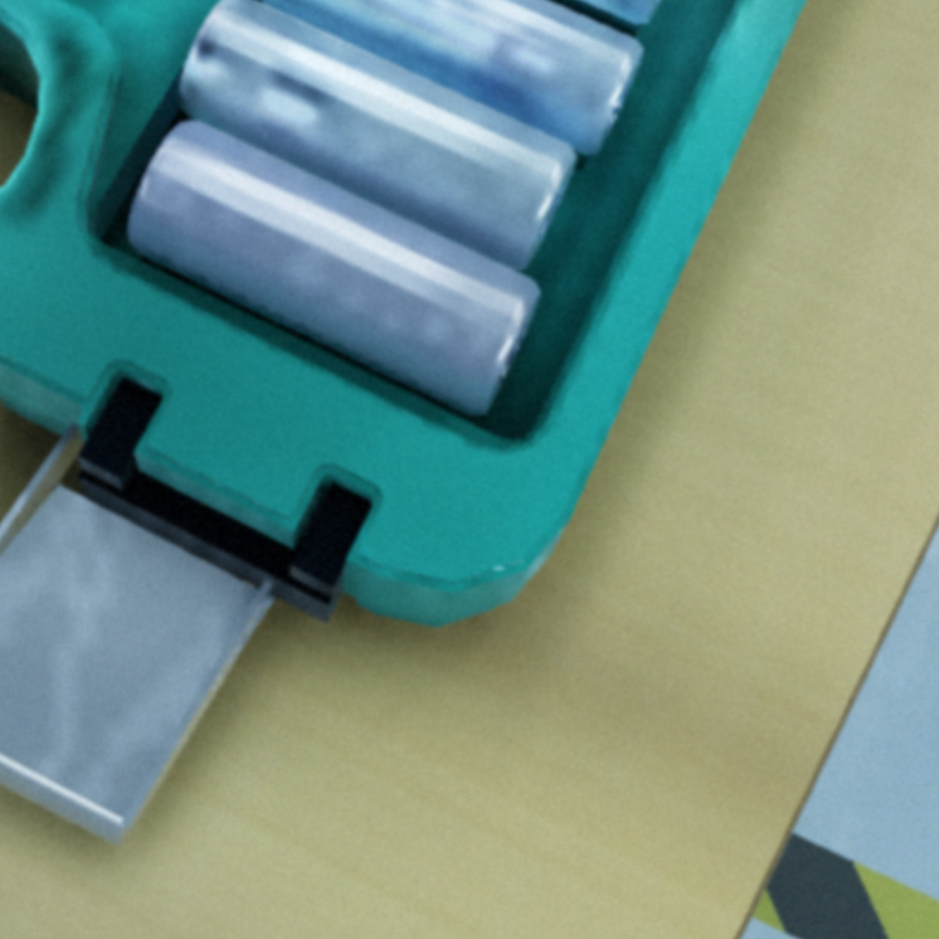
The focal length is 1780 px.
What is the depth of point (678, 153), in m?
0.222
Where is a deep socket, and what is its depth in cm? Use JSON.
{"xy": [372, 313], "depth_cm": 20.8}
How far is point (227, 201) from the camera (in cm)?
21.1
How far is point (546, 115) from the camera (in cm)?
22.4
